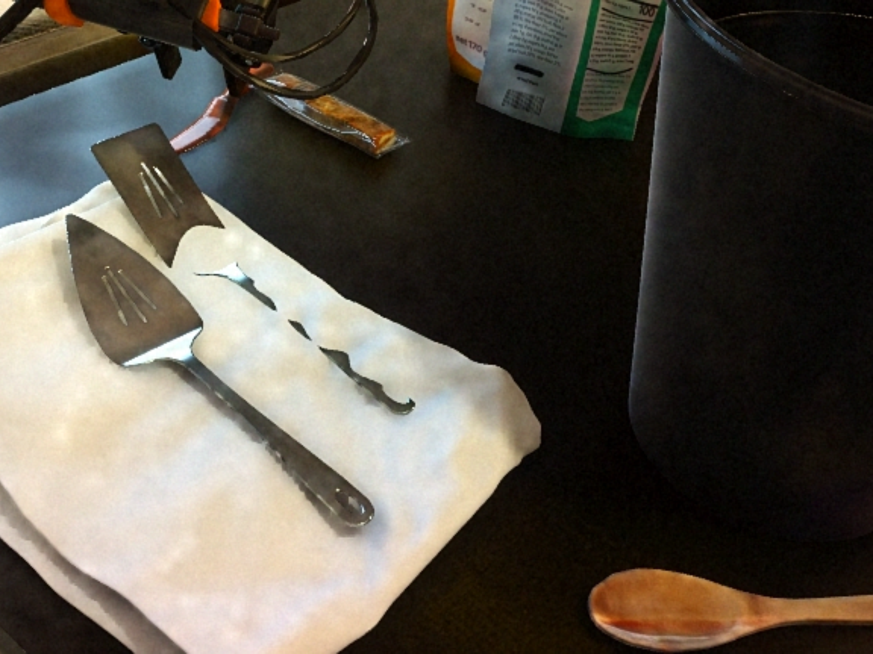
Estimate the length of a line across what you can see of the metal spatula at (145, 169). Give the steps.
True span ≈ 8.0 cm
Opposite edges: (122, 133), (186, 232)
Span in the image = √((186 − 122)² + (232 − 133)²) = 118 px
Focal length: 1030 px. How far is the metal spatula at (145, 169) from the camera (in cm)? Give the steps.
Distance from the camera = focal length × true span ÷ span in the image = 1030 × 8.0 ÷ 118 = 69.8 cm
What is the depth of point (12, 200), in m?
0.729
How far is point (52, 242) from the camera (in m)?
0.637
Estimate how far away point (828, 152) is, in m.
0.391
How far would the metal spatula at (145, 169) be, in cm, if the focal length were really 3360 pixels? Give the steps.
Distance from the camera = focal length × true span ÷ span in the image = 3360 × 8.0 ÷ 118 = 227.8 cm
